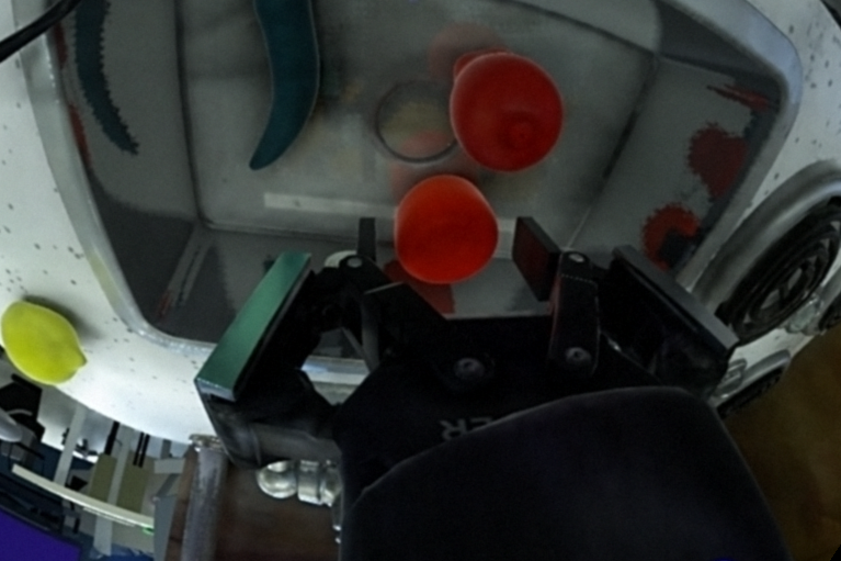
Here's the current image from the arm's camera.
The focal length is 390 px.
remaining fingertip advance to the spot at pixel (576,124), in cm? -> Roughly 0.9 cm ahead of the tips.
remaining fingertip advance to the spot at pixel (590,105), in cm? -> Roughly 0.6 cm ahead of the tips.
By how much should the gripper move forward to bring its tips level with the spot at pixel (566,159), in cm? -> Roughly 1.4 cm ahead of the tips.
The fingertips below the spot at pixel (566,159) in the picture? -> Yes.
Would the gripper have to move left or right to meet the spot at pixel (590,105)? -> Hmm, right.
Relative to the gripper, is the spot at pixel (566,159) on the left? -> no
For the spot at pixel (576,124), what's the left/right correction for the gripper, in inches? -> Approximately 2.4 in right.
